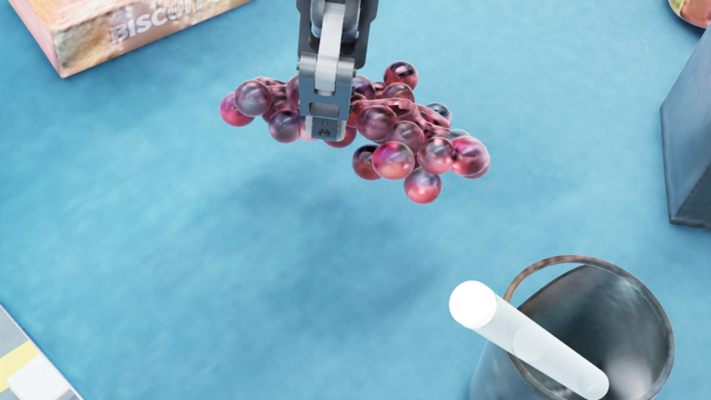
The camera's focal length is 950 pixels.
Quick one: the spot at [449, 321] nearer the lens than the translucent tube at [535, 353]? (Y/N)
N
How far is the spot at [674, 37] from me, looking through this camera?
Roughly 737 mm
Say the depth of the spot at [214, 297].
Roughly 570 mm
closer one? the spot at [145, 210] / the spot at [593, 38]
The spot at [145, 210]
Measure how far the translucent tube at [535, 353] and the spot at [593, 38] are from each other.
Roughly 357 mm
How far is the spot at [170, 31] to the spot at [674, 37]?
Roughly 383 mm
